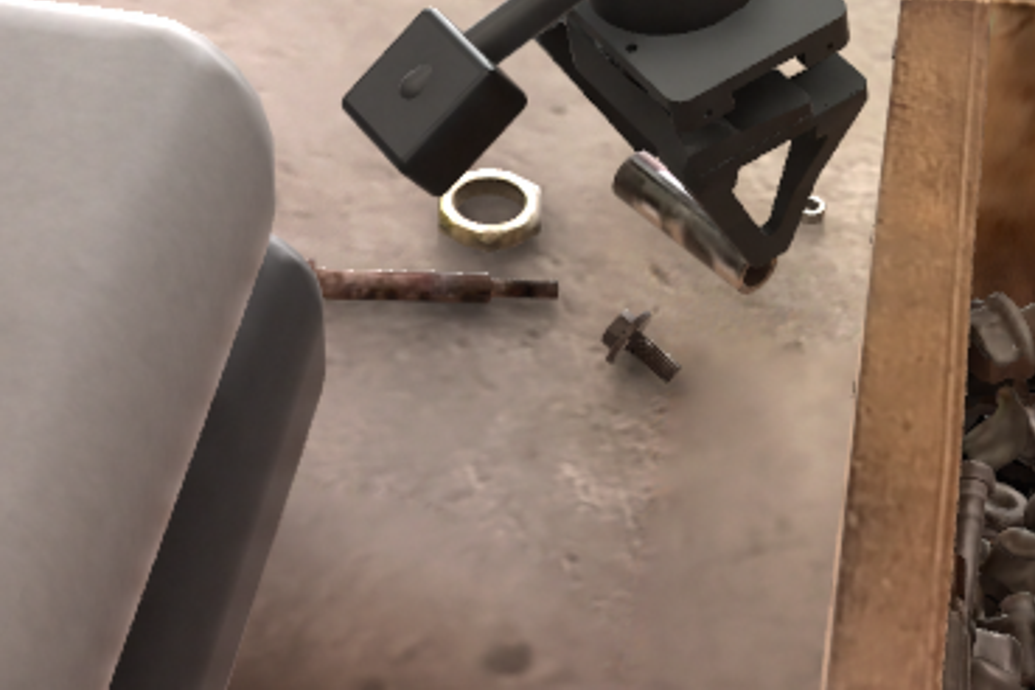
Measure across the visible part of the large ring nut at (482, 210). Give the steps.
Physical size: about 3.6 cm
Edge pixels: (437, 210), (541, 210)
Size in pixels = 541 - 437 = 104 px
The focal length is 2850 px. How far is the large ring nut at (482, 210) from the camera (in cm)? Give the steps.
Distance from the camera = focal length * physical size / size in pixels = 2850 * 3.6 / 104 = 98.7 cm
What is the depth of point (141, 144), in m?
0.70
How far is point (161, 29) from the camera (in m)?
0.73
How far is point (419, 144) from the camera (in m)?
0.84
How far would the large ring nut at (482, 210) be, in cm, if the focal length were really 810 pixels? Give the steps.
Distance from the camera = focal length * physical size / size in pixels = 810 * 3.6 / 104 = 28.0 cm
